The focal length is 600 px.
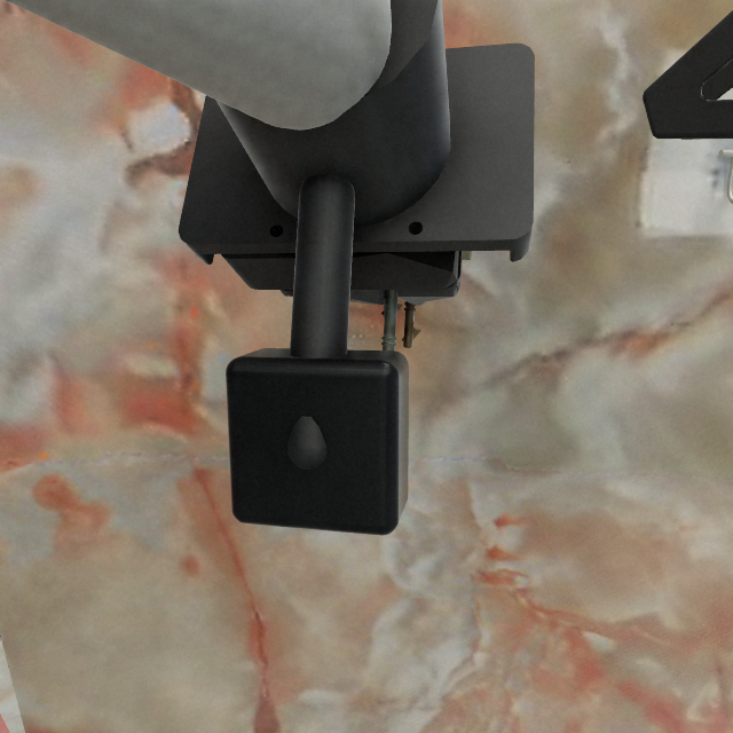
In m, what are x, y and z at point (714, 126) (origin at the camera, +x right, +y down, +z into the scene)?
(0.099, -0.068, 0.172)

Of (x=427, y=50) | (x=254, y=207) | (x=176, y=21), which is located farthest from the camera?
(x=254, y=207)

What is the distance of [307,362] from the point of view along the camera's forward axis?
13.8 cm

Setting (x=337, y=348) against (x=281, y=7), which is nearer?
(x=281, y=7)

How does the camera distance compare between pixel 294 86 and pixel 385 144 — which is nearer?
pixel 294 86

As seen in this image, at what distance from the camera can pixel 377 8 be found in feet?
0.373

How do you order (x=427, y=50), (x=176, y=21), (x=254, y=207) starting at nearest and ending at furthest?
(x=176, y=21)
(x=427, y=50)
(x=254, y=207)

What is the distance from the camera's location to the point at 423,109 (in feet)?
0.460

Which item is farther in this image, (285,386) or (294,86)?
(285,386)

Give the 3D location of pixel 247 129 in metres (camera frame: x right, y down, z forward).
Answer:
(-0.027, -0.054, 0.137)

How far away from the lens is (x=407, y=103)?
0.134 metres

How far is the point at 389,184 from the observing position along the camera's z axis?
0.154 m

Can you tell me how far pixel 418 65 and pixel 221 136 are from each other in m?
0.081

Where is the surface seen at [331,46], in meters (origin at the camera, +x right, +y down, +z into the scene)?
(-0.006, -0.058, 0.110)

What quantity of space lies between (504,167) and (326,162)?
0.175ft

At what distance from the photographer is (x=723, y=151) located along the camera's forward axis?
0.339 m

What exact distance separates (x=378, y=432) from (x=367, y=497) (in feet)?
0.052

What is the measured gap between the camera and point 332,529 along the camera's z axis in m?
0.143

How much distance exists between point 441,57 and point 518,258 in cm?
5.6

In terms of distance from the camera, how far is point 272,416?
0.460 feet

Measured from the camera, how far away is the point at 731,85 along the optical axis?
0.799ft

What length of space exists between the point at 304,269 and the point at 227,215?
0.048m
